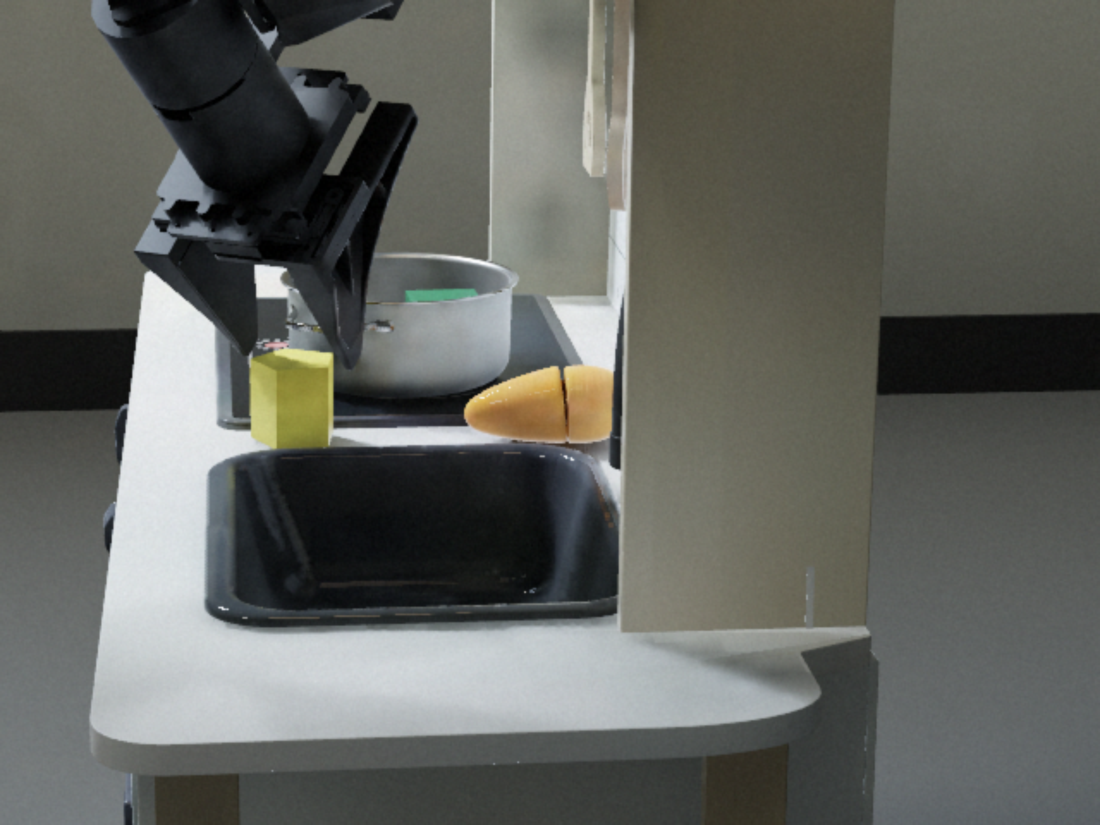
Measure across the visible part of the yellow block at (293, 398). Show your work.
Physical span ≈ 4.0 cm
Endpoints: (250, 398), (333, 398)
Apparent span = 333 - 250 = 83 px
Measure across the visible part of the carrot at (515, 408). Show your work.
Physical span ≈ 2.9 cm
Endpoints: (515, 378), (515, 439)
Apparent span = 439 - 378 = 61 px
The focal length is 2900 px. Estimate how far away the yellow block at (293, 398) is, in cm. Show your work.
Distance from the camera = focal length × physical span / apparent span = 2900 × 4.0 / 83 = 139.8 cm
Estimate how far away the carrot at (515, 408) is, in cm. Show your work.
Distance from the camera = focal length × physical span / apparent span = 2900 × 2.9 / 61 = 137.9 cm
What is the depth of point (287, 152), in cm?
129.5
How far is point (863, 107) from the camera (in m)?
1.077
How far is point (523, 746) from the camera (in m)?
1.022
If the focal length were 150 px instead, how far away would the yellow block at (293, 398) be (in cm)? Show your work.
Distance from the camera = focal length × physical span / apparent span = 150 × 4.0 / 83 = 7.2 cm
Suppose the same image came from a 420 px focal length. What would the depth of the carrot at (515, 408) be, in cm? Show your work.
Distance from the camera = focal length × physical span / apparent span = 420 × 2.9 / 61 = 20.0 cm
